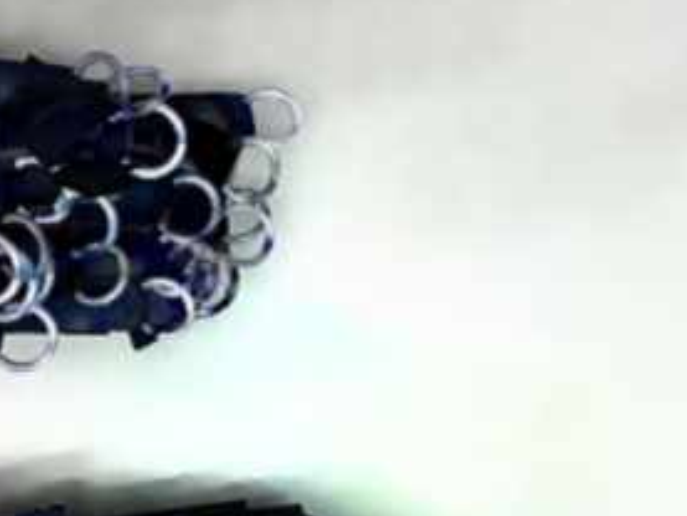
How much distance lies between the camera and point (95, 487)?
0.193 metres

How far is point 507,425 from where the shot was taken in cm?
24.1

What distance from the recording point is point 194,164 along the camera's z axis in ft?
0.559

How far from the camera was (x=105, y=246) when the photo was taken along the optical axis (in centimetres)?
15.6

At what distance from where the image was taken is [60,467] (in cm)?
18.9

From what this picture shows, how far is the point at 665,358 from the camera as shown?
0.258m

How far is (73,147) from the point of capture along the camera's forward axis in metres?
0.138

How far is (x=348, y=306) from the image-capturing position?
21.9cm

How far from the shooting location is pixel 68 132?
5.35 inches
